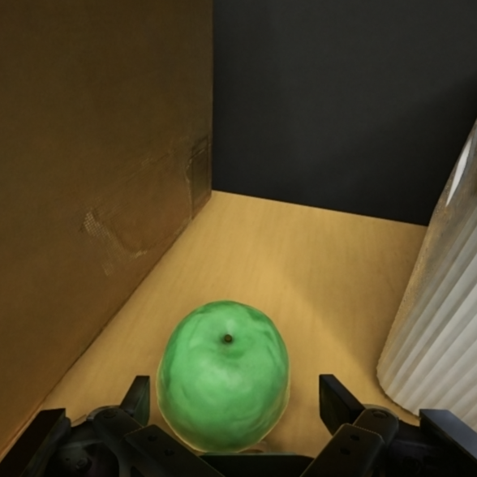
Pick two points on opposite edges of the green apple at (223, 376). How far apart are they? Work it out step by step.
Actual size ~ 7.3 cm
Endpoints: (156, 376), (290, 376)
Size in pixels = 290 - 156 = 134 px
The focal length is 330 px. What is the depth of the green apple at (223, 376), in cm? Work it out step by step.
Depth = focal length * actual size / size in pixels = 330 * 7.3 / 134 = 18.0 cm
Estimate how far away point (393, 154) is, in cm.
38.0
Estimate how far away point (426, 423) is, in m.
0.116
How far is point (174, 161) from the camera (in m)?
0.288
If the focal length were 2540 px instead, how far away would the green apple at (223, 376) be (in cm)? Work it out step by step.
Depth = focal length * actual size / size in pixels = 2540 * 7.3 / 134 = 138.4 cm
